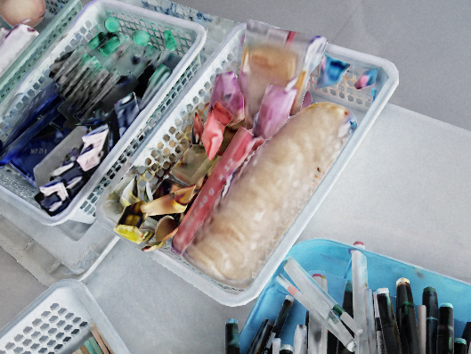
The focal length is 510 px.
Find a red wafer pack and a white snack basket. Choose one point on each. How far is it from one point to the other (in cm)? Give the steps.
Red wafer pack: pixel (227, 160), depth ≈ 62.2 cm
White snack basket: pixel (379, 87), depth ≈ 63.3 cm
Gap in the image plane ≈ 21.0 cm
Depth gap = 63.3 - 62.2 = 1.1 cm
Total distance = √(gap in the image plane² + depth gap²) = √(21.0² + 1.1²) = 21.0 cm
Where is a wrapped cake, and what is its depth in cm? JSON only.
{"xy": [288, 57], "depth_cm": 65.1}
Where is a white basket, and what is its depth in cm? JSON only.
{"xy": [101, 12], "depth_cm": 83.1}
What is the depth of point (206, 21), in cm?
83.3
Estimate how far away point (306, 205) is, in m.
0.554
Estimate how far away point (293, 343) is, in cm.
55.8
